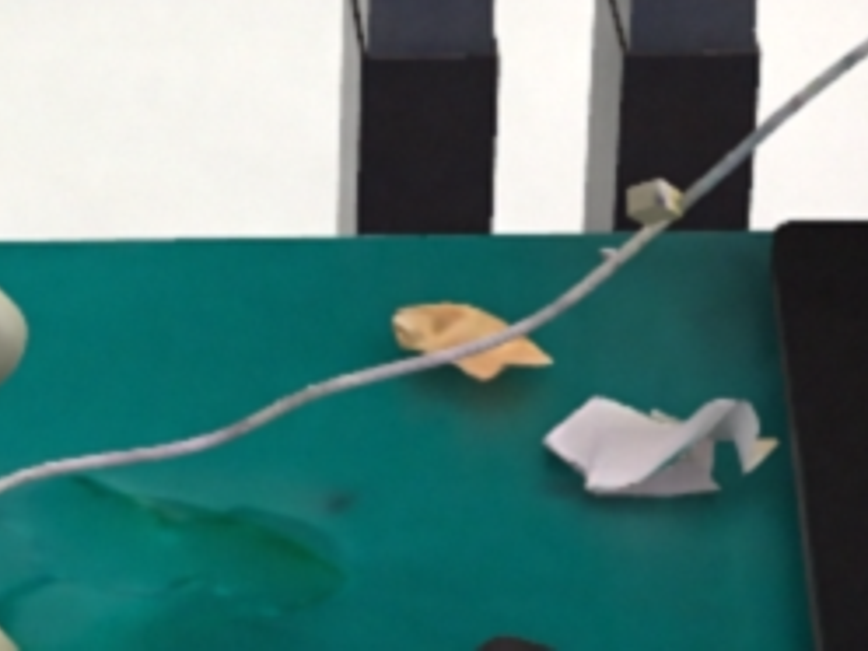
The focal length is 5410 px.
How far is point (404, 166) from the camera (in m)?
1.958
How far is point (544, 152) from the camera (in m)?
3.064
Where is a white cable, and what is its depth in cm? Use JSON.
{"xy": [663, 208], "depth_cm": 131.4}
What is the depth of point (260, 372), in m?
1.548
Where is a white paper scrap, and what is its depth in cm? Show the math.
Position in the image: (593, 439)
Edges: (543, 444), (769, 449)
Apparent span = √((769 − 543)² + (449 − 444)²) = 226 px
Physical span ≈ 6.3 cm
Distance = focal length × physical span / apparent span = 5410 × 6.3 / 226 = 150.8 cm
